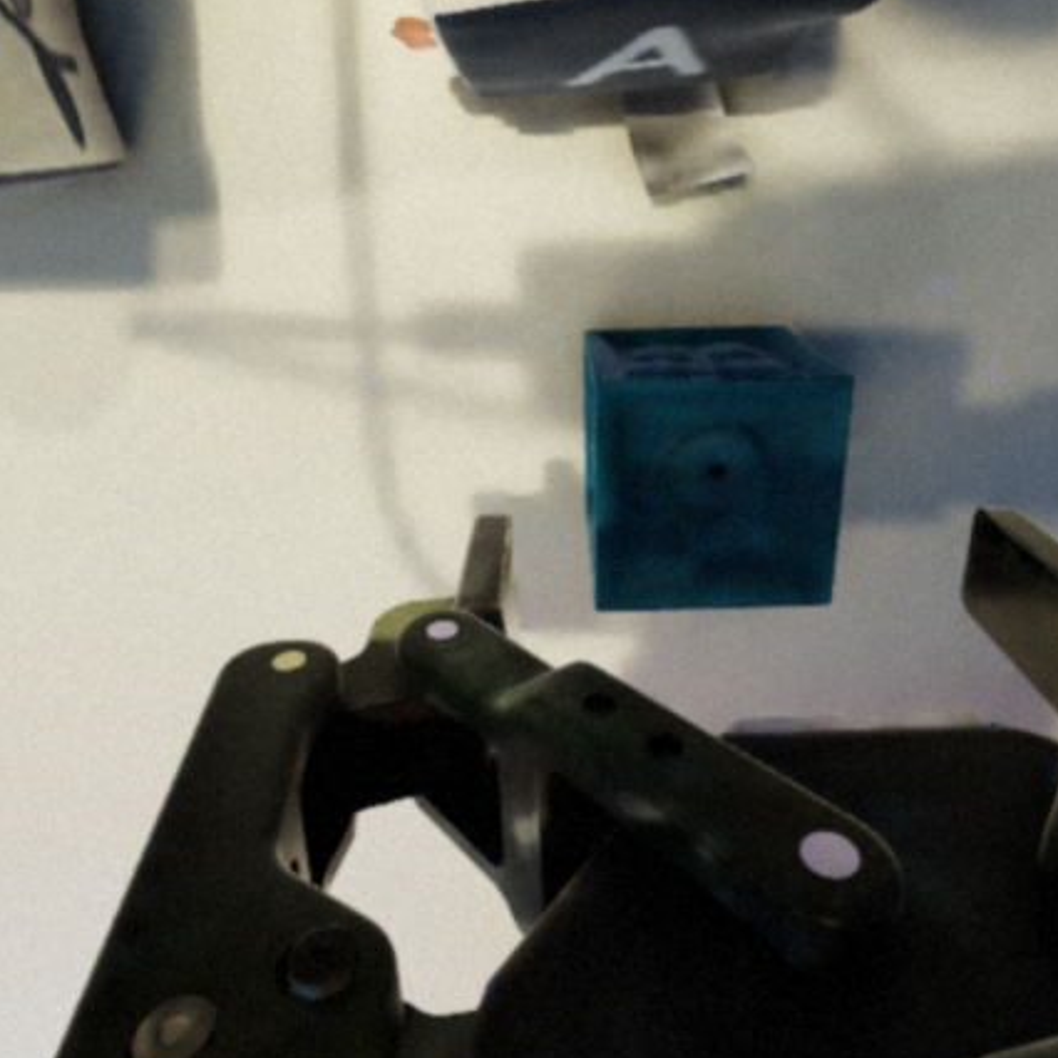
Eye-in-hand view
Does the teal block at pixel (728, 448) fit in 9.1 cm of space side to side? yes
